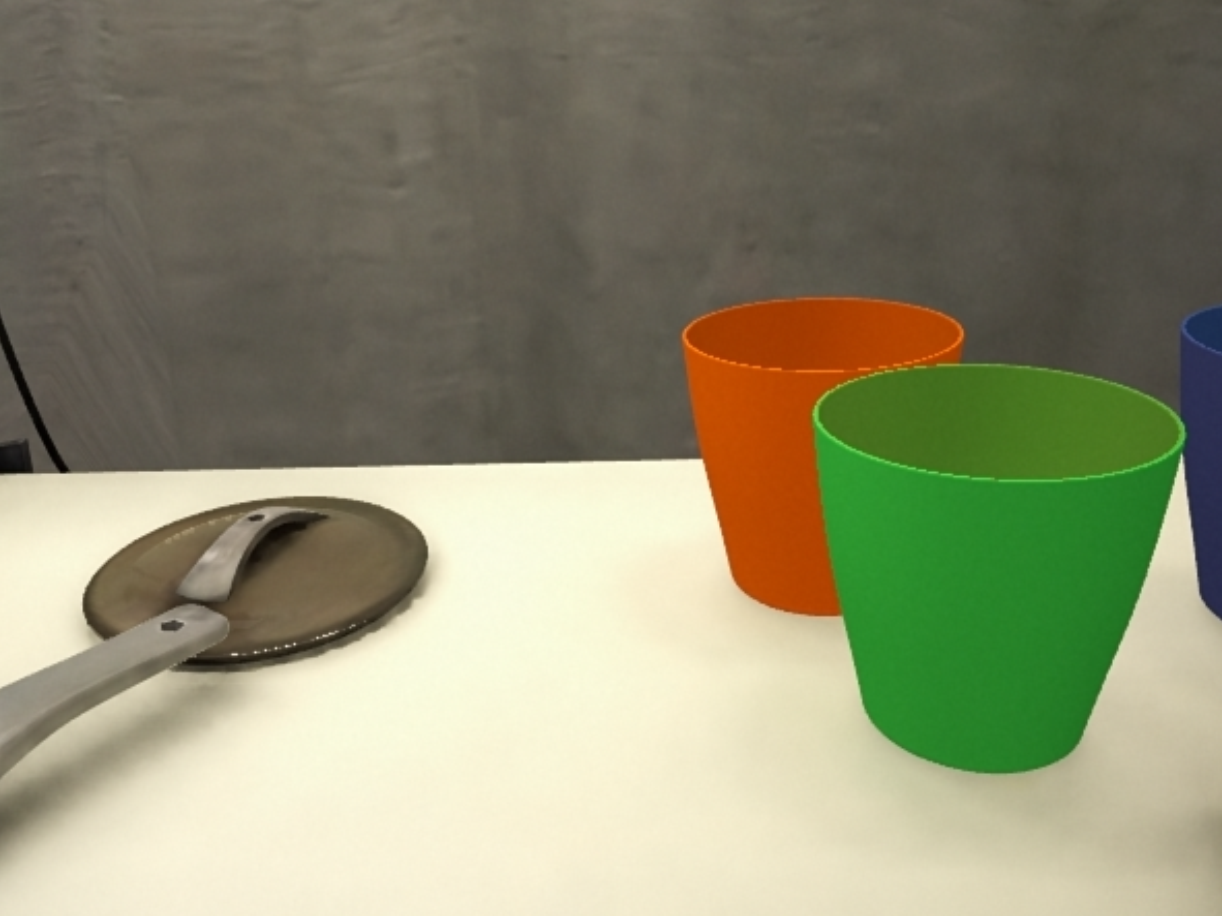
In real life, the green cup at (1024, 617) is about 101 mm long.
